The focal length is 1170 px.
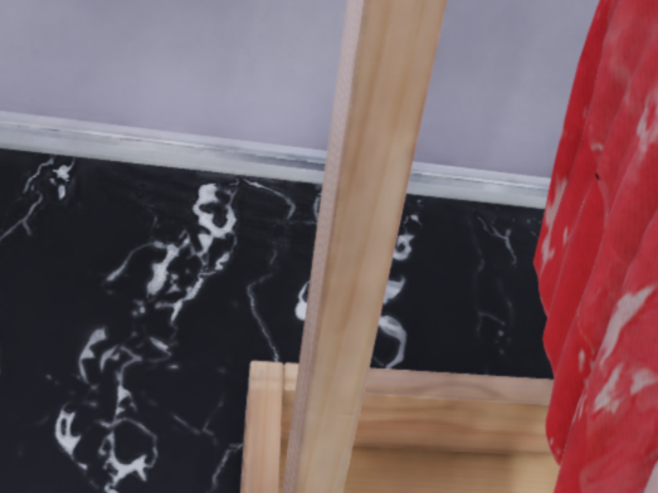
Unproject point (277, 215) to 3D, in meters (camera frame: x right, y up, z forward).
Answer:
(-0.031, 0.019, 0.709)

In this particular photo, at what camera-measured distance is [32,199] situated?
698 millimetres

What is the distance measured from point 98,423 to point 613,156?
1.026 feet

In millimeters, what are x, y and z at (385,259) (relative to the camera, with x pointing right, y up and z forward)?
(15, -3, 300)

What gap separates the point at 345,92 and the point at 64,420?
375mm

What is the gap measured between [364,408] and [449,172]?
0.793 ft

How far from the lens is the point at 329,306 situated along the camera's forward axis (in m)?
0.315

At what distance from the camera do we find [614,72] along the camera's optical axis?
1.385ft

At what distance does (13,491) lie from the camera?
0.575 meters

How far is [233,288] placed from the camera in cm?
66.9

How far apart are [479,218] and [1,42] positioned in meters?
0.311

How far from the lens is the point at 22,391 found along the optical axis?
24.08 inches

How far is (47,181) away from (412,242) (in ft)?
0.722

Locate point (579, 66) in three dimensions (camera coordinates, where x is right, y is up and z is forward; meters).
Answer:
(0.100, 0.072, 0.462)

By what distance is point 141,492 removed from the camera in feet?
1.904

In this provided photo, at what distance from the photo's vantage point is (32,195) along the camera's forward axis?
0.700 m

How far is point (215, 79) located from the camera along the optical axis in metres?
0.743
